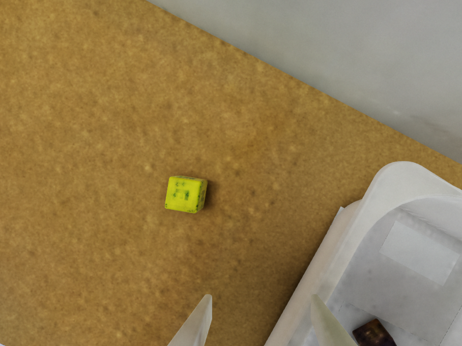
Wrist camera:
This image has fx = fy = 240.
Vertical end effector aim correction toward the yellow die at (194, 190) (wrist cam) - Up
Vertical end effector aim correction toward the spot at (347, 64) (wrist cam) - Up
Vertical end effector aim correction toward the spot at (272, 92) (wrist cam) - Up
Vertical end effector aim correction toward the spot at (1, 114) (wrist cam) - Up
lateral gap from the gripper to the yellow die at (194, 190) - 73 millimeters left
